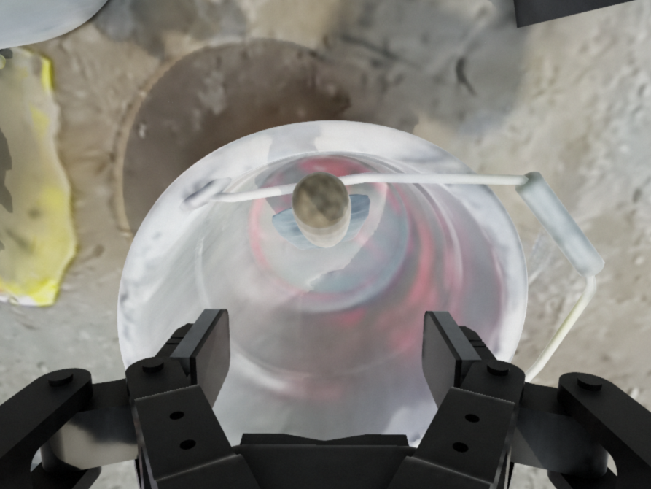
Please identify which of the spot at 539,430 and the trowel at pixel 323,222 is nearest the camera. the spot at 539,430
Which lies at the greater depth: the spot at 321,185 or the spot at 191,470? the spot at 321,185
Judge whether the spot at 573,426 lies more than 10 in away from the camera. no
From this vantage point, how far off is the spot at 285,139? around 10.8 in
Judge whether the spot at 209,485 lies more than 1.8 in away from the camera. yes
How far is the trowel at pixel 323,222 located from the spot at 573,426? around 5.8 in
